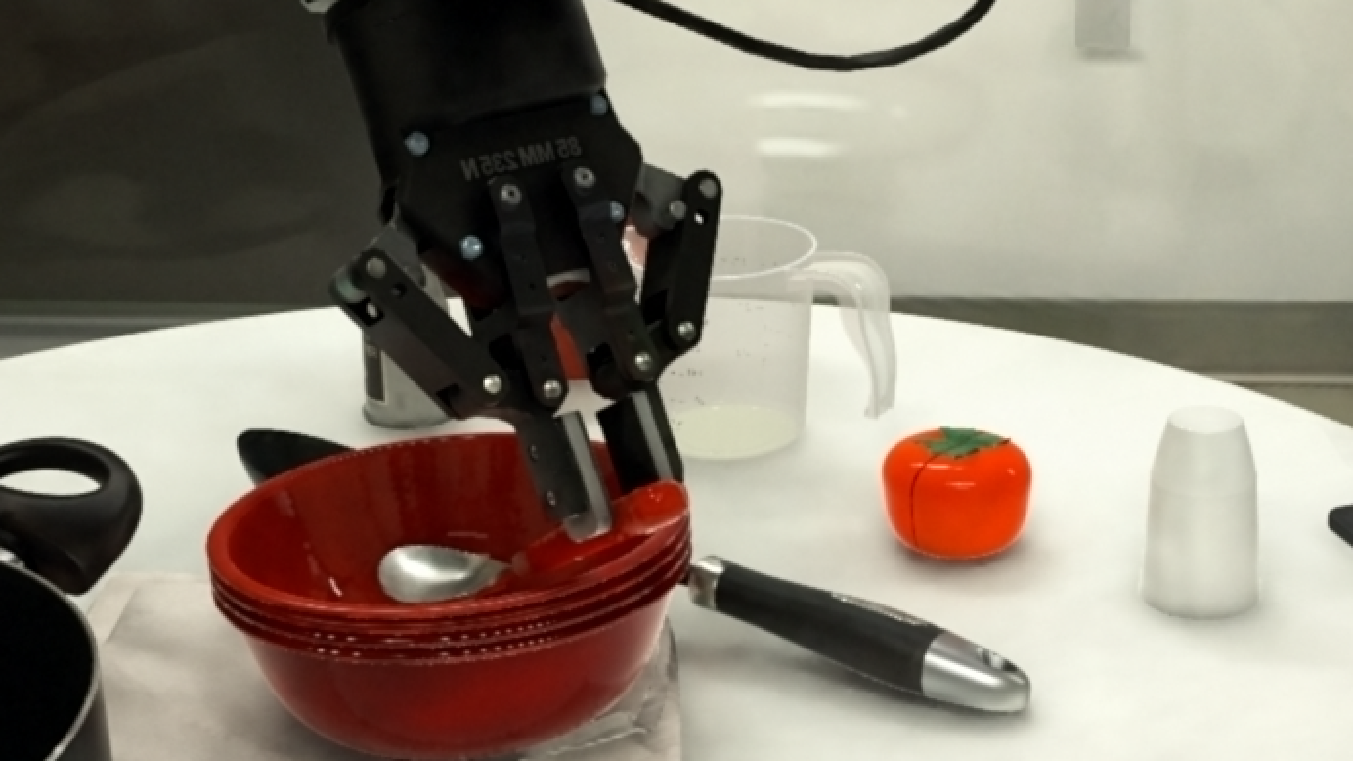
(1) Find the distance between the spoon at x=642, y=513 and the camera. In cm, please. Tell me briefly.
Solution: Close to 75.7 cm.
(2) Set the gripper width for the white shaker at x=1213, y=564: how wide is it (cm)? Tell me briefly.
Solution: Looks like 3.9 cm.
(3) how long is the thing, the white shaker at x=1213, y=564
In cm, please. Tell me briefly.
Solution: 7.8 cm or so.
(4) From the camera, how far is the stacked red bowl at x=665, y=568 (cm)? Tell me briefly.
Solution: The stacked red bowl at x=665, y=568 sits about 85.7 cm away.
